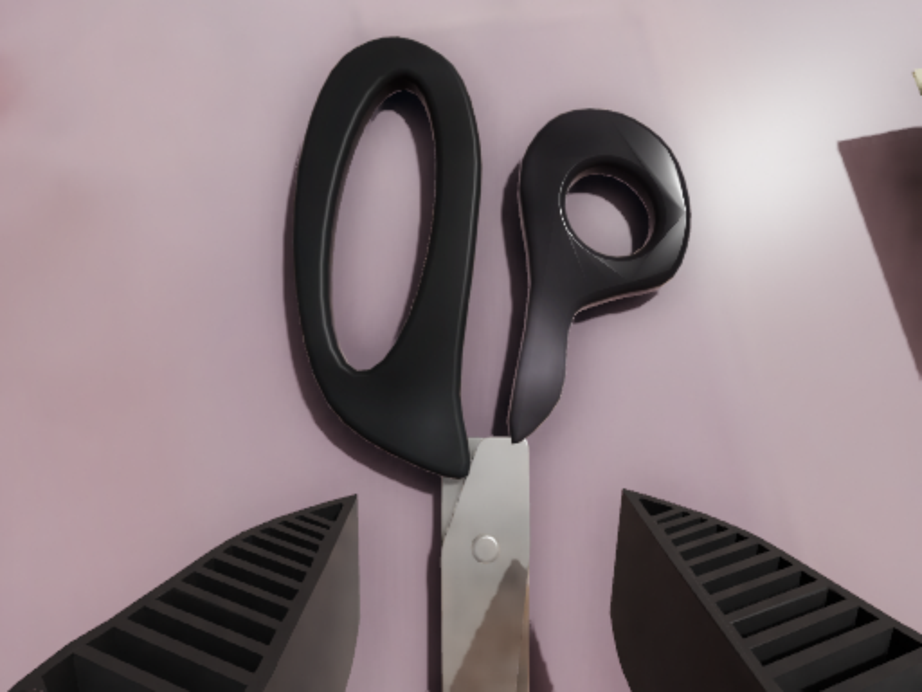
If the end effector wanted to touch the spot at (436, 312), how should it shift along each of its own axes? Tell me briefly.
0.9 centimeters to the left, 3.6 centimeters up and 3.3 centimeters forward to get there.
how far do I still have to push forward to be even with the black handled scissors at (485, 633)
Tell me briefly.
About 0.9 centimeters.
Is the pointing axis of your fingers within 1 centimeter of the black handled scissors at (485, 633)? (Y/N)
N
Along the gripper's pointing direction, would the spot at (456, 402) lie beyond a 5 centimeters advance? (Y/N)
N
What's the camera depth reading for the spot at (445, 664)? Tell me briefly.
It's about 10.8 centimeters away.
distance left right from fingers to the spot at (456, 402)? Tell me briefly.
Close to 0.5 centimeters to the left.
sideways move needed to align with the spot at (445, 664)? Tell me briefly.
From here, 0.7 centimeters to the left.
